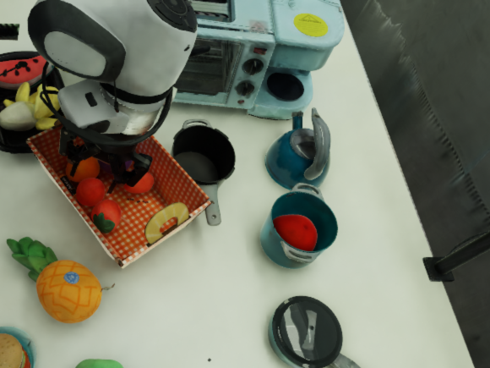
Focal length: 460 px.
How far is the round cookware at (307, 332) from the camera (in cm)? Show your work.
Physical size ≈ 11.2 cm
Edges: (272, 332), (341, 332)
Size in pixels = 341 - 272 = 69 px
Depth = focal length · physical size / size in pixels = 460 · 11.2 / 69 = 74.7 cm
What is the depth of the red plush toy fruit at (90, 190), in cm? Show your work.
Physical size ≈ 4.8 cm
Edges: (90, 177), (90, 206)
Size in pixels = 206 - 177 = 29 px
Depth = focal length · physical size / size in pixels = 460 · 4.8 / 29 = 76.1 cm
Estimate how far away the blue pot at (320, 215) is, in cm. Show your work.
Physical size ≈ 13.3 cm
Edges: (266, 255), (325, 203)
Size in pixels = √((325 - 266)² + (255 - 203)²) = 79 px
Depth = focal length · physical size / size in pixels = 460 · 13.3 / 79 = 77.4 cm
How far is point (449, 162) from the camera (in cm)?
141.9
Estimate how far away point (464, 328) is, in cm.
133.4
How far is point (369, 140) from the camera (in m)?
0.981
